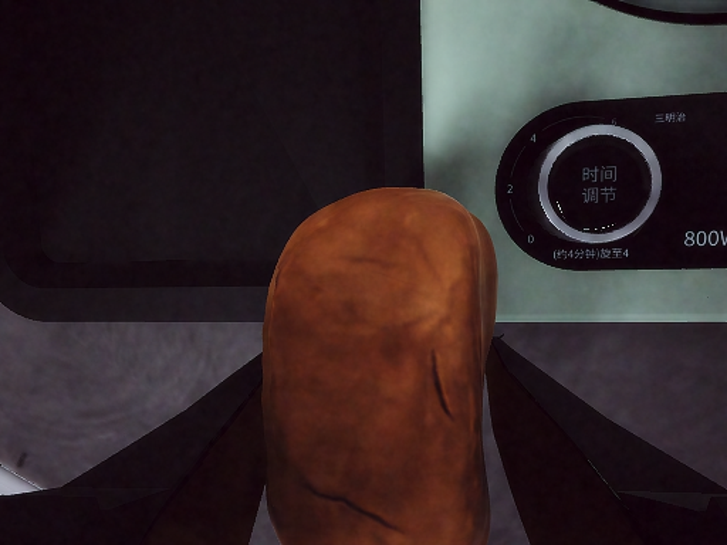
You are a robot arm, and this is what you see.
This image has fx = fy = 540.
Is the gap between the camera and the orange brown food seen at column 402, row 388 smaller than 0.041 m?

No.

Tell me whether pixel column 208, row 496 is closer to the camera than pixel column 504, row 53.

Yes.

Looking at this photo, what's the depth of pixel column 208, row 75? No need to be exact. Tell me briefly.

It's roughly 0.19 m from the lens.

